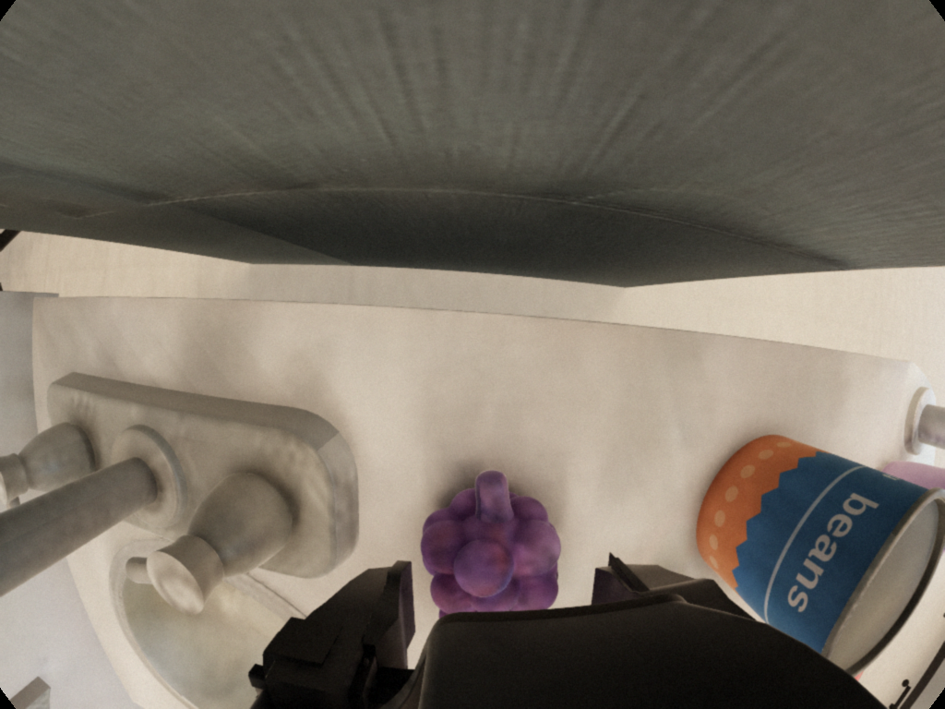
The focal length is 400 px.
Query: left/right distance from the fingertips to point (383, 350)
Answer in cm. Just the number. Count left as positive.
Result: 3.7
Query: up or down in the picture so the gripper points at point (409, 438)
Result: up
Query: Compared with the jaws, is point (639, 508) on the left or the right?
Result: right
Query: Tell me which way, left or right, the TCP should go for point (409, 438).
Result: left
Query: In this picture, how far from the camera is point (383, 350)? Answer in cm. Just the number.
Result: 12.2
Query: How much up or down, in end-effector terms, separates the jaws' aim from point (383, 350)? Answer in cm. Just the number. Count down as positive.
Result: -6.7
